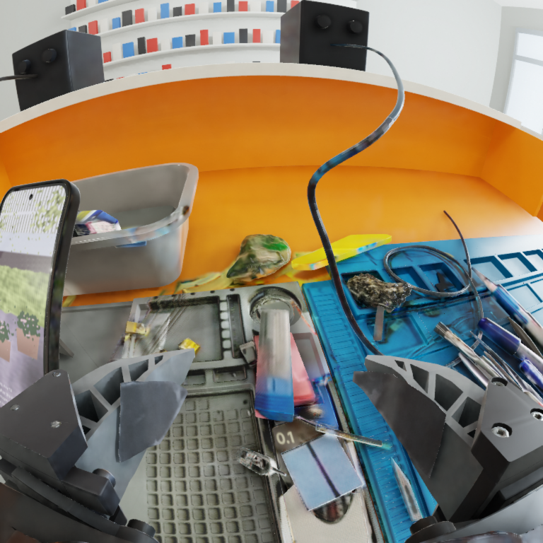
camera range to the point at (42, 99):
10.3 inches
depth diff the marker pen at (511, 348) - the small elongated container at (279, 401):
1.0 inches
camera depth of the point at (129, 302):
7.9 inches
sensor-to-point at (6, 231) distance:
4.6 inches
the point at (51, 230) camera distance:
4.4 inches
